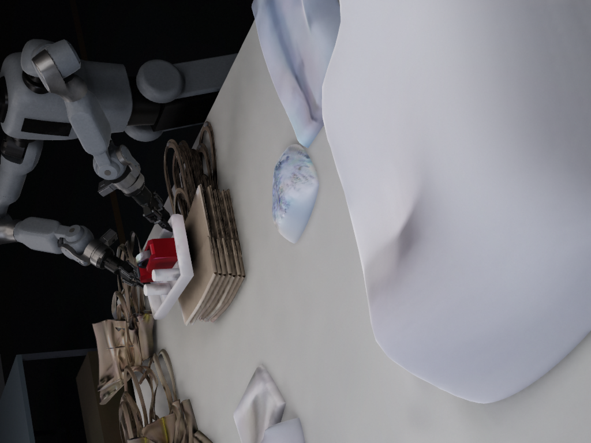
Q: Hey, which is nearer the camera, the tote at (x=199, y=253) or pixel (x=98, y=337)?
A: tote at (x=199, y=253)
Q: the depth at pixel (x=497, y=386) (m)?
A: 2.55
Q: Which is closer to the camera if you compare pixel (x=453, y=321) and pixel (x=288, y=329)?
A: pixel (x=453, y=321)
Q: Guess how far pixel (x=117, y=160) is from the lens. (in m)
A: 3.79
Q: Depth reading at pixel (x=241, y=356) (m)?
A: 3.99
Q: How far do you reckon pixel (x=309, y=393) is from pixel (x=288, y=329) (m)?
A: 0.20
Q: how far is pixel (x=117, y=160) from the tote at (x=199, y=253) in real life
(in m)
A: 0.38
